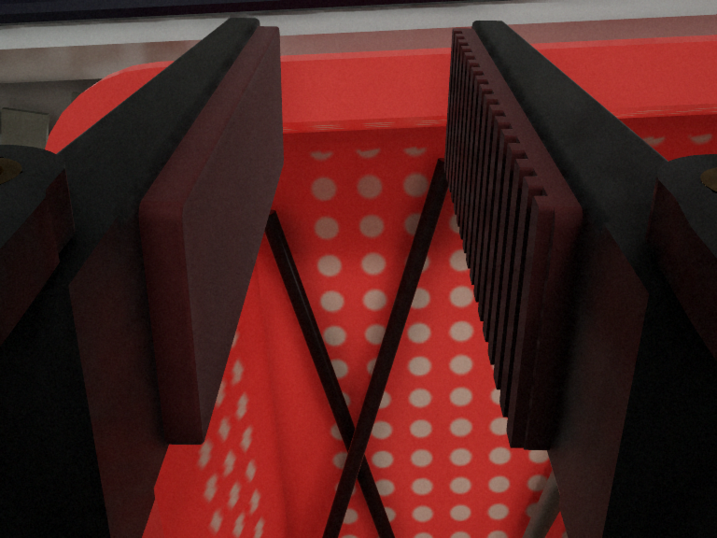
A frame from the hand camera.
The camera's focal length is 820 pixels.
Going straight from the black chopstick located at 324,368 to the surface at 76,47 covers 4.8 inches.
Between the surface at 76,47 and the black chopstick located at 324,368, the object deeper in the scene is the black chopstick located at 324,368.
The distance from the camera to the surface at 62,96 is 9.2 inches.
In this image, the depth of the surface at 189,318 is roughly 2.4 inches.
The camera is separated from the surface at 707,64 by 6.3 inches.
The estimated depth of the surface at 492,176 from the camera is 3.1 inches.
